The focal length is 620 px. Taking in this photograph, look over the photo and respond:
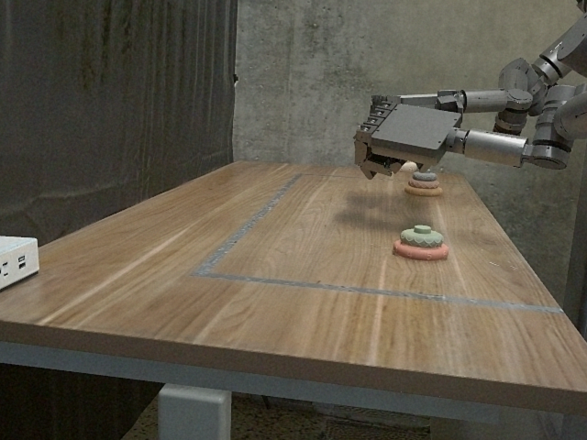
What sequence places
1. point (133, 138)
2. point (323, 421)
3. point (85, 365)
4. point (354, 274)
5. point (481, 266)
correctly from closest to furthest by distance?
point (85, 365), point (354, 274), point (481, 266), point (133, 138), point (323, 421)

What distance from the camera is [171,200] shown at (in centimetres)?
134.6

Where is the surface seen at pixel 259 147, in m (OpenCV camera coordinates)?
(-0.116, -0.245, 2.088)

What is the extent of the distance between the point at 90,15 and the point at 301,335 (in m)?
0.663

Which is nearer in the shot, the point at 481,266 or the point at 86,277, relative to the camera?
the point at 86,277

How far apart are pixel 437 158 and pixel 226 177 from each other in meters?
0.791

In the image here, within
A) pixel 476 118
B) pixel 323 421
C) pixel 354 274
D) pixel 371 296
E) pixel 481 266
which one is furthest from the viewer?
pixel 323 421

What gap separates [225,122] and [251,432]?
1015 millimetres

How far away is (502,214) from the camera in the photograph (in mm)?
1998

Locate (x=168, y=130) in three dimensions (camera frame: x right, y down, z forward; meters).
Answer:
(-0.288, -0.206, 1.422)

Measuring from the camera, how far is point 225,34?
1826 mm

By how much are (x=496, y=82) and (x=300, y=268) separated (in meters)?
1.304

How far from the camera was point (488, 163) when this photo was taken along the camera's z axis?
6.482ft

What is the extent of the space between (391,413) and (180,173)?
116.4 centimetres

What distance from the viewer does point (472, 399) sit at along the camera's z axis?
576mm

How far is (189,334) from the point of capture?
2.085 feet

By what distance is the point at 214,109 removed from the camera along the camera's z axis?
70.58 inches

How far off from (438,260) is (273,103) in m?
1.216

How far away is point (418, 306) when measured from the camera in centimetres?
75.1

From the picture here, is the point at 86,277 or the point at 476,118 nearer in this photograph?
the point at 86,277

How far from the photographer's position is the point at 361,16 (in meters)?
1.955

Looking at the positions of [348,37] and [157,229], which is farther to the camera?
[348,37]

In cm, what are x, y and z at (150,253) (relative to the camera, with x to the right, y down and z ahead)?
(-21.4, 5.0, 92.5)
